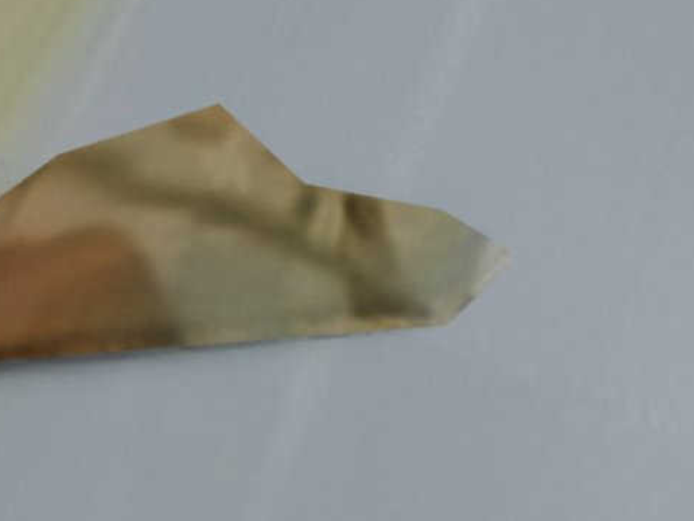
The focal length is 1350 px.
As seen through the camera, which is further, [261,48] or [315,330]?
[261,48]

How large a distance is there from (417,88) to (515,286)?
4.5 centimetres

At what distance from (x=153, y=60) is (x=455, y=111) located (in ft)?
0.189

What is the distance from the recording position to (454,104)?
26.0 centimetres

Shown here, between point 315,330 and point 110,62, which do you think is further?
point 110,62

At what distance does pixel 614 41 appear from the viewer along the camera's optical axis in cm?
27.4

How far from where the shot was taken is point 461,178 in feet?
0.828

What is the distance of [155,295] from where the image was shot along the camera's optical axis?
228 millimetres

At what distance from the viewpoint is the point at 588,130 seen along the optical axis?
262 mm

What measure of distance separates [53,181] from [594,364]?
10.0cm

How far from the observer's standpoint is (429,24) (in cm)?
26.9

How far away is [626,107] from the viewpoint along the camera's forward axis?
0.874ft

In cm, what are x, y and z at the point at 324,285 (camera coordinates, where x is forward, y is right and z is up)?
(23.5, -0.4, -0.4)

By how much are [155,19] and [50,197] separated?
4.4cm

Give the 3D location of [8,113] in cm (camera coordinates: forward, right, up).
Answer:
(24.4, -6.0, 2.6)

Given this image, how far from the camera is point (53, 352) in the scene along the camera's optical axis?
22.1 centimetres

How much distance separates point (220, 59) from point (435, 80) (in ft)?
0.136

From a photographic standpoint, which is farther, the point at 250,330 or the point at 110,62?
the point at 110,62

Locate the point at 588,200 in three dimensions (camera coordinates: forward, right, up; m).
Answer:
(0.254, 0.046, 0.011)

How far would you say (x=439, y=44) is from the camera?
0.267m

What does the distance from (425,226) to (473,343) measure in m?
0.024
